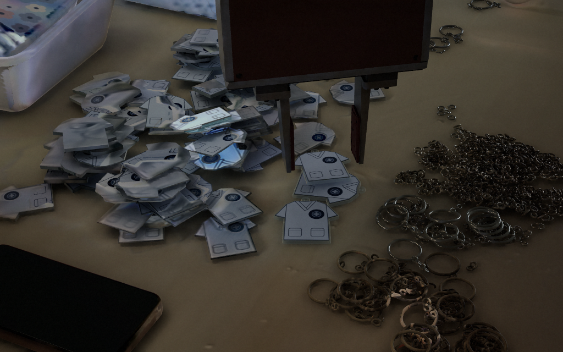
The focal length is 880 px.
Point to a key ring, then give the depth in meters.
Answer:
[406, 220], 0.678 meters

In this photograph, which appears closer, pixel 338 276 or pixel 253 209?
pixel 338 276

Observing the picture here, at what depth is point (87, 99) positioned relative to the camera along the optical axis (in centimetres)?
82.5

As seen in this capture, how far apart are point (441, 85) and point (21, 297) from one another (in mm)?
456

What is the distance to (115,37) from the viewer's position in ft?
3.179

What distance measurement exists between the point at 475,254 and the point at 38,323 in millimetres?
316

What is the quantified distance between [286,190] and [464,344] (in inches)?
8.50

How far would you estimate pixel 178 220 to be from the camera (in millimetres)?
675

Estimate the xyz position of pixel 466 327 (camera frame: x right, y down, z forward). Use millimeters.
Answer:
(123, 101, 587)

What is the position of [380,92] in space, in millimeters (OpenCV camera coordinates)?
(96, -81, 848)

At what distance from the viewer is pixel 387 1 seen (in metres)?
0.621

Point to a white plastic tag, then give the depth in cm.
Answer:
(315, 174), 73.0 cm

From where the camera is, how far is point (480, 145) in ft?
2.502

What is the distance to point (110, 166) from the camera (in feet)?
2.370

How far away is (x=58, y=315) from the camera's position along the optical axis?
1.949ft

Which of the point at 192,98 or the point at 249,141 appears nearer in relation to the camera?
the point at 249,141

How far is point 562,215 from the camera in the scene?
68.2 cm

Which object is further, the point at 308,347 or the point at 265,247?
the point at 265,247

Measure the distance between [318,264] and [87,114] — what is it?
0.854 feet
